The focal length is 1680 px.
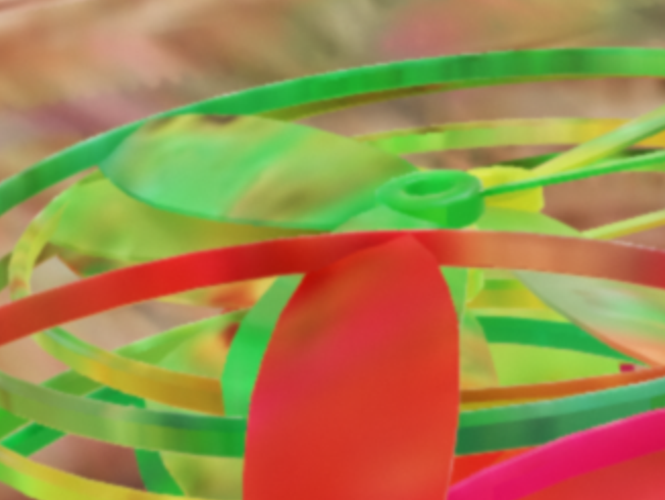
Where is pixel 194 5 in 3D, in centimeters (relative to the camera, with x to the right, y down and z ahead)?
(-2.2, -4.0, 27.4)

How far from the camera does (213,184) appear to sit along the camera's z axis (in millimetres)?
230

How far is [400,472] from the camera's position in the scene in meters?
0.13

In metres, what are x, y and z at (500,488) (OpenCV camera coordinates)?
(0.014, 0.020, 0.140)

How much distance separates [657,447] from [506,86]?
0.15 metres

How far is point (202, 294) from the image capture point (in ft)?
0.74

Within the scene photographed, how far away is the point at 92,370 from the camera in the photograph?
0.18 m

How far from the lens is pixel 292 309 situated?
0.539 ft

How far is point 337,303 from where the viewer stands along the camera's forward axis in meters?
0.16

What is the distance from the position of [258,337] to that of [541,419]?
1.30 inches

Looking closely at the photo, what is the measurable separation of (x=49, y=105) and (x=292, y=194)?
0.07m

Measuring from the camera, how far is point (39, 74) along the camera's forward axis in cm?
27.6

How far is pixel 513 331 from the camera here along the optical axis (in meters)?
0.23

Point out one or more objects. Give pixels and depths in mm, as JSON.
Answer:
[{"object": "green plastic ring", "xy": [256, 182], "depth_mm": 226}, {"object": "red plastic ring", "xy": [351, 398], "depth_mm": 145}]
